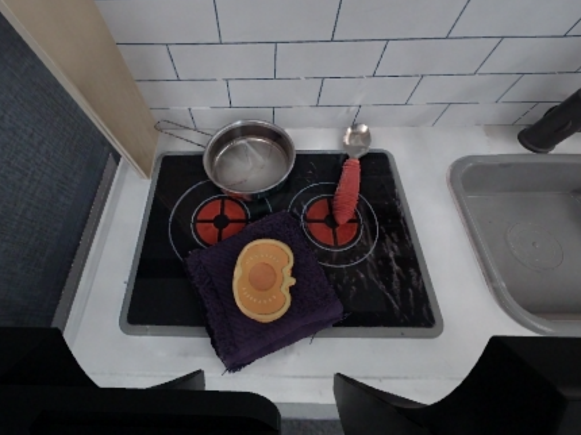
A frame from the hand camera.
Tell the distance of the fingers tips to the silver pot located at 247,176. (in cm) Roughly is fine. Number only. 19
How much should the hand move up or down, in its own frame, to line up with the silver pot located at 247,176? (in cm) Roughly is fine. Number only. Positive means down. -7
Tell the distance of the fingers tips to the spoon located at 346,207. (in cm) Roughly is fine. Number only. 17
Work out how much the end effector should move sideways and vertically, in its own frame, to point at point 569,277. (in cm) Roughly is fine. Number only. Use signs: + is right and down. (35, 4)
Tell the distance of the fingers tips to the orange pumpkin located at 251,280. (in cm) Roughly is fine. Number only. 7
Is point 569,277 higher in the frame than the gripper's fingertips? yes
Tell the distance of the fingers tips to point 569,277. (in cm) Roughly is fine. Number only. 39
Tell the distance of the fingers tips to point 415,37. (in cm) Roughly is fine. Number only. 28
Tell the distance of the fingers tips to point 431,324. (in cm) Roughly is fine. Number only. 16
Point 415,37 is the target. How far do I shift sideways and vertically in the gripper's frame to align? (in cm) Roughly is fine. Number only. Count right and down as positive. (13, -20)
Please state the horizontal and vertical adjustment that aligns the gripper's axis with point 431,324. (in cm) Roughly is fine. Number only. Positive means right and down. (14, 3)
